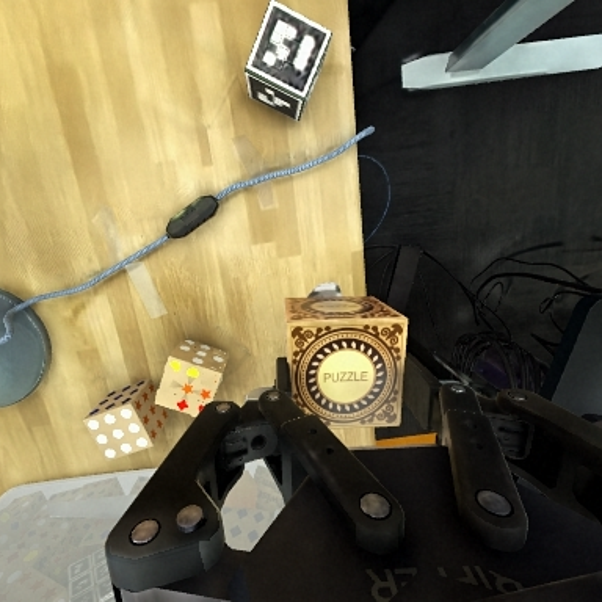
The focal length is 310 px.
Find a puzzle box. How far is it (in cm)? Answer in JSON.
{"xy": [350, 362], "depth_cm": 15.2}
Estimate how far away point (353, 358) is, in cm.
15.2
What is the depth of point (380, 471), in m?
0.08
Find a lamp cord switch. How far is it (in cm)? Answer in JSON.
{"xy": [198, 207], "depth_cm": 31.5}
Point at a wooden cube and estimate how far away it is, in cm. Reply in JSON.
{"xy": [203, 364], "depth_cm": 31.9}
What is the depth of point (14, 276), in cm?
34.3
